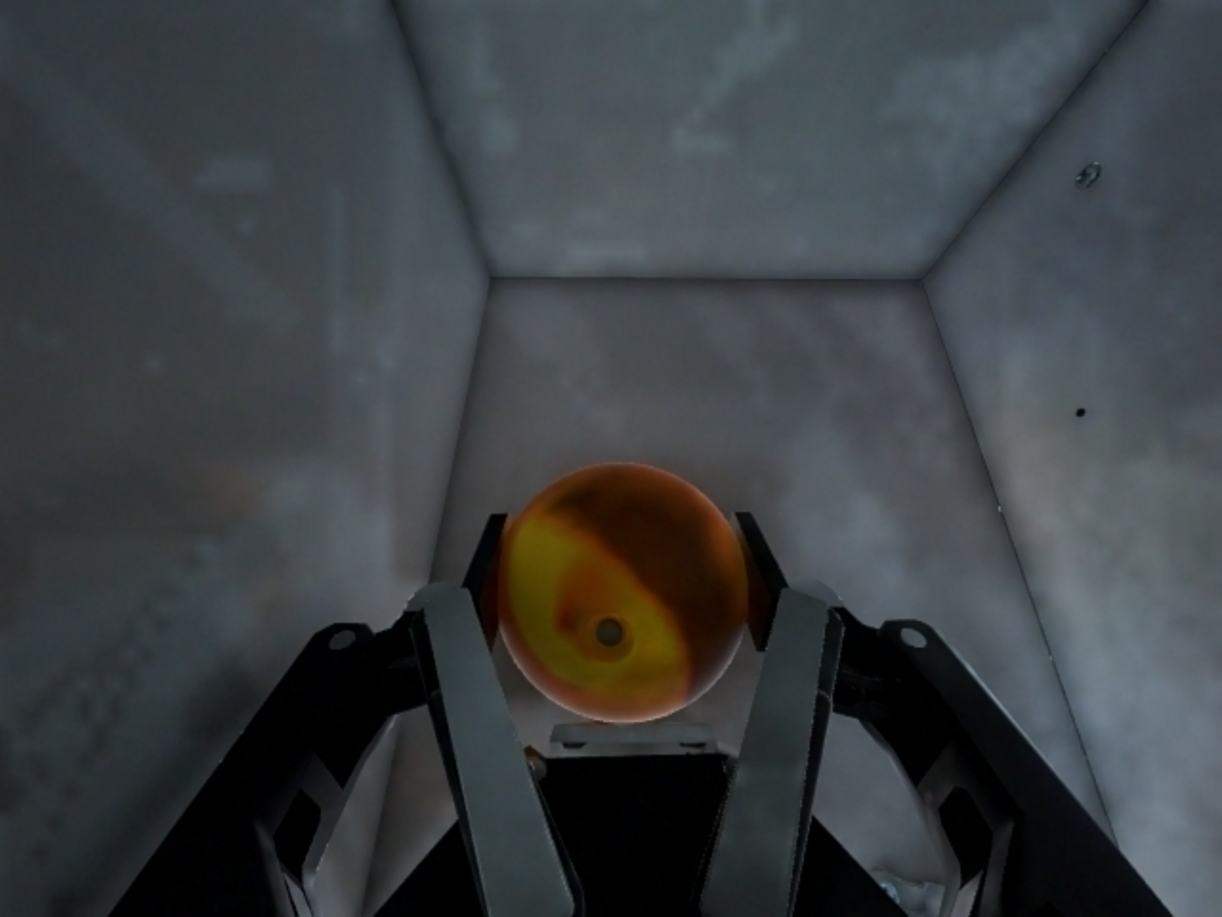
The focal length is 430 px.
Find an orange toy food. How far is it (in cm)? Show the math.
Position in the image: (610, 629)
Edge pixels: (623, 462), (623, 721)
Span in the image = 721 − 462 = 259 px
Real span ≈ 6.9 cm
Distance from the camera = focal length × real span ÷ span in the image = 430 × 6.9 ÷ 259 = 11.5 cm
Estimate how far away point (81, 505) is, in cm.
6.3
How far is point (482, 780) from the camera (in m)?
0.064
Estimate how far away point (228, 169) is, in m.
0.085
